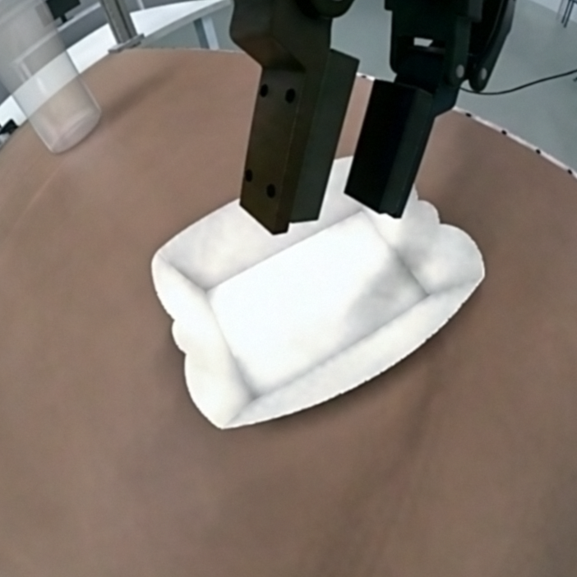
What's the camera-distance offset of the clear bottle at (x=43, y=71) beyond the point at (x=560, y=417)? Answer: roughly 7.1cm
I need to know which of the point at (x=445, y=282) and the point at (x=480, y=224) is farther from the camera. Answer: the point at (x=480, y=224)
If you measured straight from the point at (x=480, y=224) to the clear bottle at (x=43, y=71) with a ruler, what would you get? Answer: roughly 44.0cm
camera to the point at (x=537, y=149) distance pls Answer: roughly 19.9cm
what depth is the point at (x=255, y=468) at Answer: roughly 13.6cm
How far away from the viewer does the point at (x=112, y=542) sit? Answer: roughly 12.0cm
